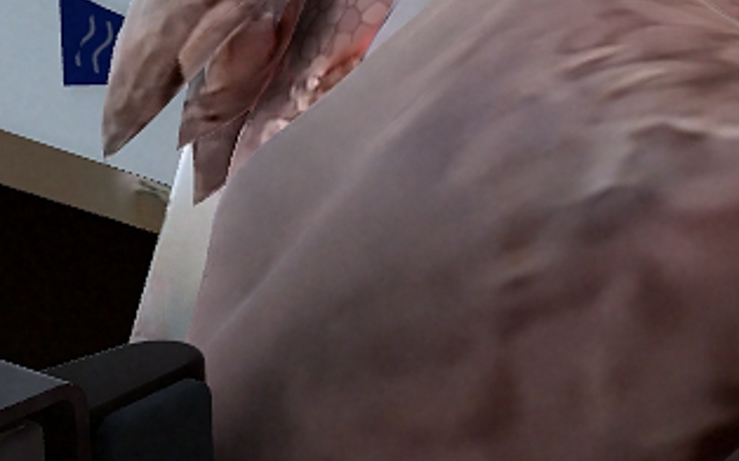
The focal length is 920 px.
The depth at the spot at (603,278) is 0.115 m.
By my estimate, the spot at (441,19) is 0.195 m from the camera.
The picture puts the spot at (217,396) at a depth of 0.159 m.
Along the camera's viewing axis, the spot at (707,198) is 0.110 m out.
